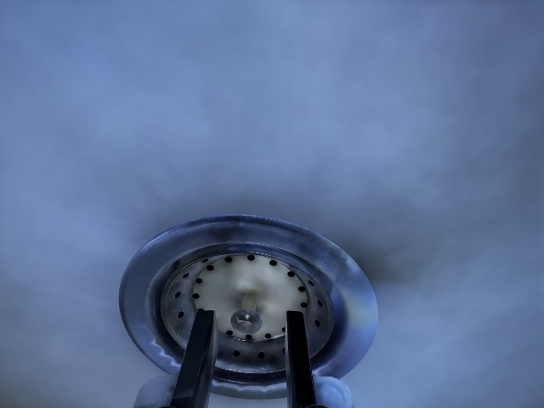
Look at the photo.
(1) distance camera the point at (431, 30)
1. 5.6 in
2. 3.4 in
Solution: 2.
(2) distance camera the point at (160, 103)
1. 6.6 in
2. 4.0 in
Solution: 2.
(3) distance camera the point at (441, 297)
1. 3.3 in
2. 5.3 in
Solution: 2.
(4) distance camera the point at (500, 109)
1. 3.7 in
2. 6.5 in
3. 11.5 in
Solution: 1.
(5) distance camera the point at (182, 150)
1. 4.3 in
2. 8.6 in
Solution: 1.
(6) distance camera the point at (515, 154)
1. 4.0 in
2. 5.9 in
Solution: 1.
